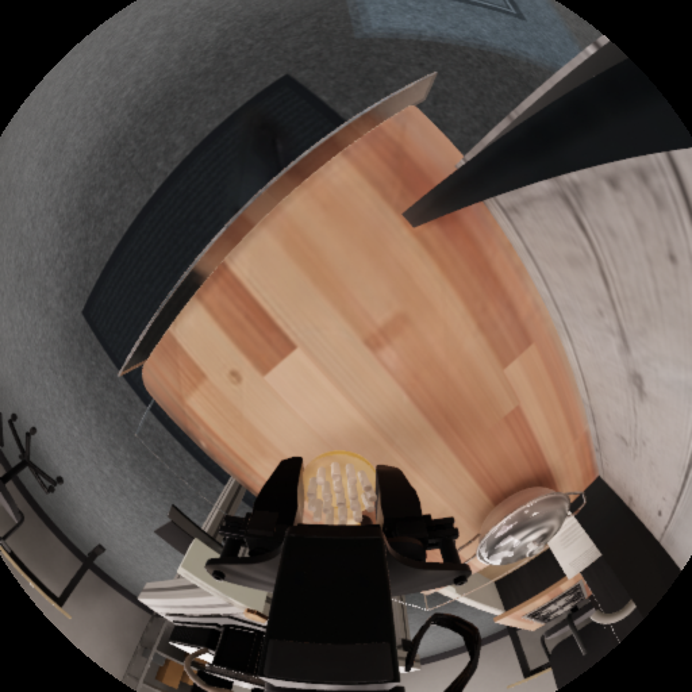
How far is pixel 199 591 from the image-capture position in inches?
7.80

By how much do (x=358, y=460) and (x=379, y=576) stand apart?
7.8 cm

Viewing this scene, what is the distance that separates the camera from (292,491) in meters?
0.11

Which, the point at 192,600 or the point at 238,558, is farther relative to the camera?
the point at 192,600

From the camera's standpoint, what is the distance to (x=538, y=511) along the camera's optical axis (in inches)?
5.79

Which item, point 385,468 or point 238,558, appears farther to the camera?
point 385,468

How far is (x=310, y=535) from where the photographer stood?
63mm

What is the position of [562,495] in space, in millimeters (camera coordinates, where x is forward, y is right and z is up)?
(154, 176, -121)

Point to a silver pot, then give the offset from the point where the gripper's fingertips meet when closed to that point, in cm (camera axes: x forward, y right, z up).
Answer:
(502, 514), offset (3.0, 12.5, -6.1)

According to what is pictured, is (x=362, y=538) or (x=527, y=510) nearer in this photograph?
(x=362, y=538)

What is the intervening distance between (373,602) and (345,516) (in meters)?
0.08

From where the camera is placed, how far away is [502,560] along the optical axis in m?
0.16

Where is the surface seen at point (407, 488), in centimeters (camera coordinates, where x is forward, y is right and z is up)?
(10.8, 2.7, -6.2)

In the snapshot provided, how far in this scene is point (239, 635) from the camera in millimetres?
178

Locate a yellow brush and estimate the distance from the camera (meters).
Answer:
(329,481), 0.129 meters

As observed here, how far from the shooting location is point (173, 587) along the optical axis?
22.3 cm

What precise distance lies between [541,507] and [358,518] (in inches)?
5.88

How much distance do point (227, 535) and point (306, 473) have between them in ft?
0.17

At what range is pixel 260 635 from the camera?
0.18 m
